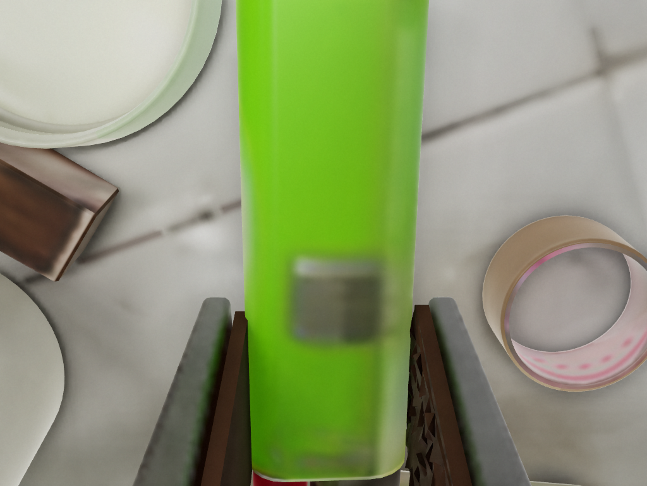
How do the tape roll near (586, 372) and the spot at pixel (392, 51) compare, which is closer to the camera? spot at pixel (392, 51)
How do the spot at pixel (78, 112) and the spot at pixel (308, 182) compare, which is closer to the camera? spot at pixel (308, 182)
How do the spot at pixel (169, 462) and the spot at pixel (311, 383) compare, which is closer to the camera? spot at pixel (169, 462)
